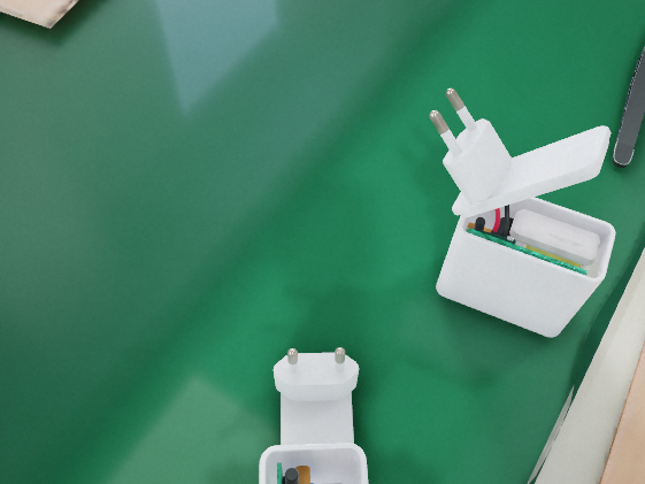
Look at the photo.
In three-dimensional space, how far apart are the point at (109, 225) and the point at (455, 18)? 9.8 inches.
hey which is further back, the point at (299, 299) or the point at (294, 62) The point at (294, 62).
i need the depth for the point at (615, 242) 12.8 inches.
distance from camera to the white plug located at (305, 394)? 10.5 inches.
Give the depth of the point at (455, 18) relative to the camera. 16.1 inches.
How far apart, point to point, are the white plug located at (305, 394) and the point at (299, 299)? 2.1 inches.
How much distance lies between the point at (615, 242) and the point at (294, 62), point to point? 8.1 inches.
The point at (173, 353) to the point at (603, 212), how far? 8.9 inches.
